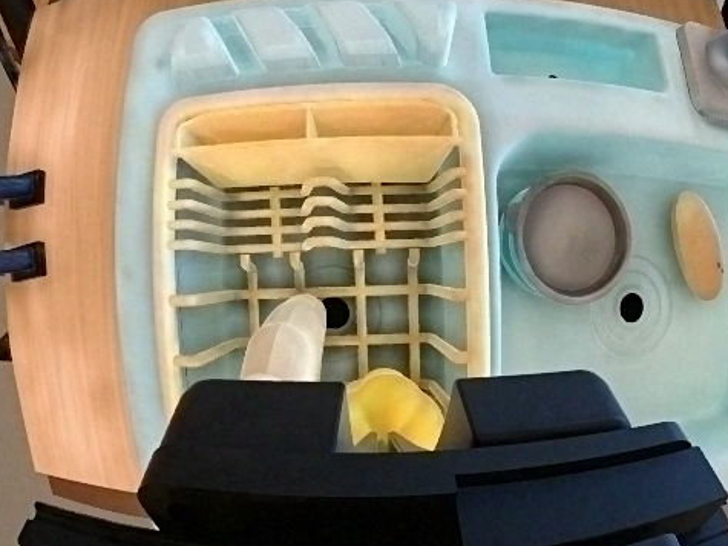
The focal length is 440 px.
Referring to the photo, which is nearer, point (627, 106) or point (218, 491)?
point (218, 491)

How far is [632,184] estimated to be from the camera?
0.22 meters

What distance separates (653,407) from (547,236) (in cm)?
14.1

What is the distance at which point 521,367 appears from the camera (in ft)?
0.73

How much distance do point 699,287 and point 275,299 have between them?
0.24 m

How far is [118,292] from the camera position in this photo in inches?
6.62

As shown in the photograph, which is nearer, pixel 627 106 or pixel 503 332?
pixel 627 106

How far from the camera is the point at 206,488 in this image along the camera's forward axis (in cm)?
3.4

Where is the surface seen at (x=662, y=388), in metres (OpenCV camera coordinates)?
(0.188, 0.073, 0.222)

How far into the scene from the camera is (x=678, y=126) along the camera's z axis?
16.2 centimetres

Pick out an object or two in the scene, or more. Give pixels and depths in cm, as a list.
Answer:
- blue clamp (23,258): 23.7 cm
- yellow dish rack (298,123): 17.0 cm
- orange-brown potato (688,233): 19.8 cm

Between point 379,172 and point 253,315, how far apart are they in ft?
0.30

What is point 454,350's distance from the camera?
0.540 feet

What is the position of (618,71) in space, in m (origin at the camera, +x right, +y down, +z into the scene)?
(0.143, -0.115, 0.198)

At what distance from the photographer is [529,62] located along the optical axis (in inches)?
7.87

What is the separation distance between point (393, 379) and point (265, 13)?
0.500 ft

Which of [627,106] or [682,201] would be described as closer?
[627,106]

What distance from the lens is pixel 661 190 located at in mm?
220
